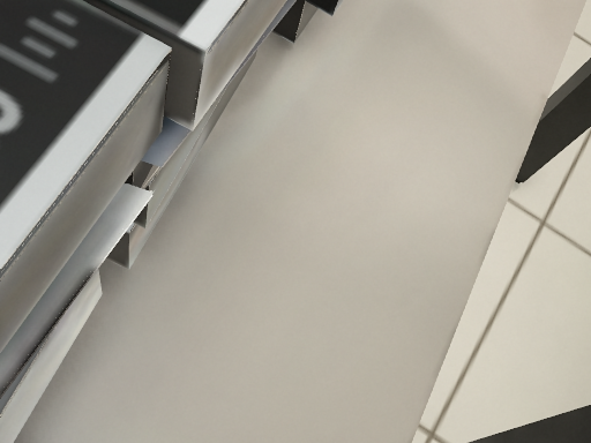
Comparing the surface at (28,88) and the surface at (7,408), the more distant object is the surface at (7,408).
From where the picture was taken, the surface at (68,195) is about 3.8 in away.
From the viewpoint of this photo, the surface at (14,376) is 4.1 in away.
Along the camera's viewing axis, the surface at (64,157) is 3.7 in out.
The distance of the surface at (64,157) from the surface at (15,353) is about 1.2 in.
